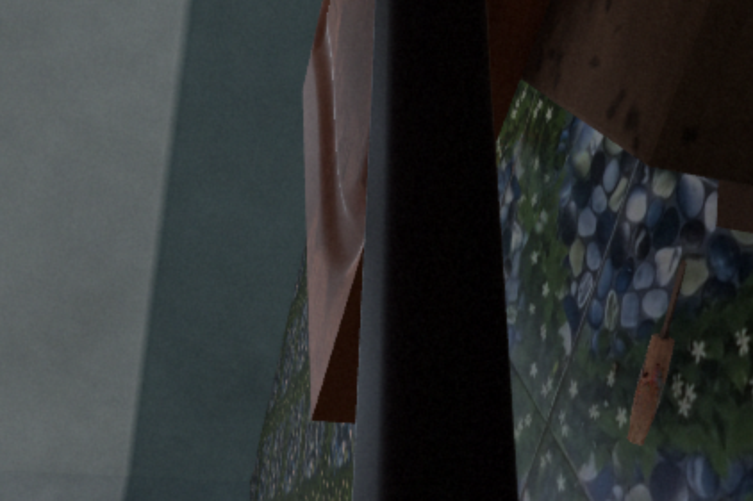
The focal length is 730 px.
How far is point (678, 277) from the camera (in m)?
0.725
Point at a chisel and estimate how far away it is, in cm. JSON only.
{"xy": [637, 421], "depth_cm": 74.4}
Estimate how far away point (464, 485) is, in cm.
7.4
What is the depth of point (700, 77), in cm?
9.0
